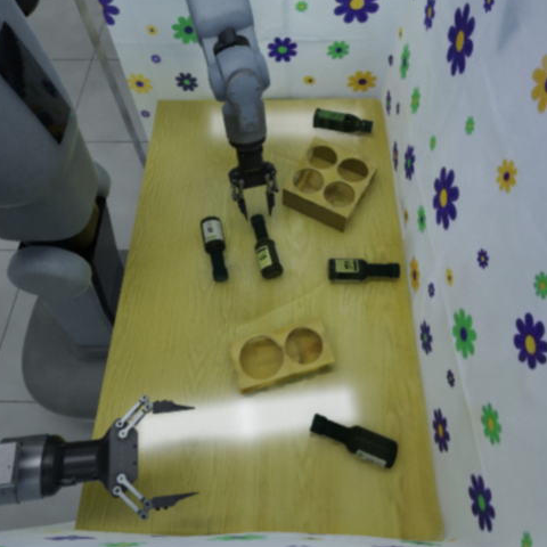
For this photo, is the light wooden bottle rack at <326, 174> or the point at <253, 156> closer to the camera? the point at <253, 156>
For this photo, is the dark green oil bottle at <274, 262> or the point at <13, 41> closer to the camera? the point at <13, 41>
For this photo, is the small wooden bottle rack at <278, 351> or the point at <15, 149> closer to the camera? the point at <15, 149>
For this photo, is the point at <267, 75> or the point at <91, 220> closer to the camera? the point at <267, 75>
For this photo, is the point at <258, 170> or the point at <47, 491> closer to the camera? the point at <47, 491>
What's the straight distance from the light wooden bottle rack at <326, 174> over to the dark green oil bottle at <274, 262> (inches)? 9.6 inches
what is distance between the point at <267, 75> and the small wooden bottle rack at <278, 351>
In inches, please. 19.7 inches
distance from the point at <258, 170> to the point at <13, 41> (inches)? 17.2 inches
